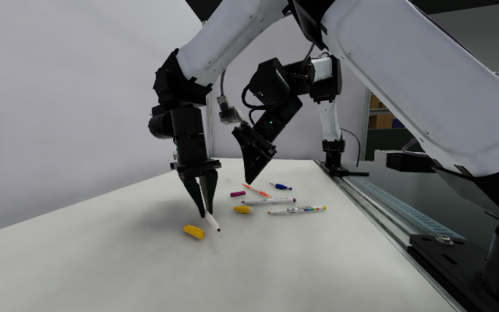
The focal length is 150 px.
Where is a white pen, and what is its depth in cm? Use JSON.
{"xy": [262, 201], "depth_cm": 38.0}
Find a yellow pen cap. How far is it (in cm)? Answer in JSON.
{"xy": [187, 228], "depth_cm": 27.2}
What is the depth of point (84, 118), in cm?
44.6
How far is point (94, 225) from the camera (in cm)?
30.4
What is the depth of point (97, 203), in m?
0.40
